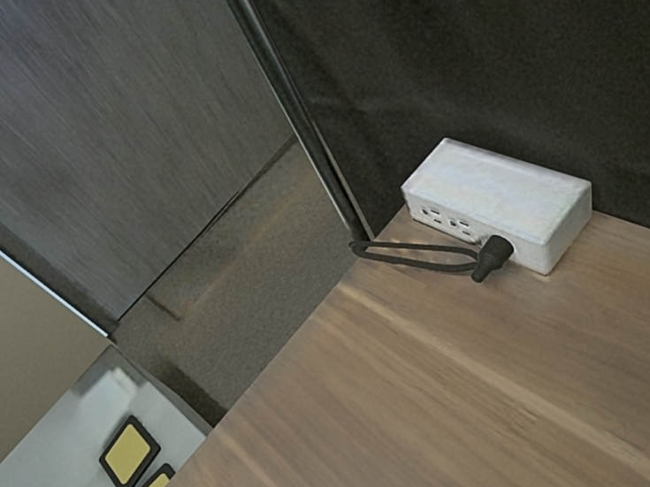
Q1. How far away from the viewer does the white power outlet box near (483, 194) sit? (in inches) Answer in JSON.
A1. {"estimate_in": 20.0}

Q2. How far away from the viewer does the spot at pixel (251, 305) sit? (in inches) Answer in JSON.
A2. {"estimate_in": 68.3}

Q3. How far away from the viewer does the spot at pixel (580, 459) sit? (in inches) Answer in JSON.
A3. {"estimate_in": 16.1}

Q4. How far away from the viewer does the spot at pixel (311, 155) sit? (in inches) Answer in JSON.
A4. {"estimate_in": 27.2}

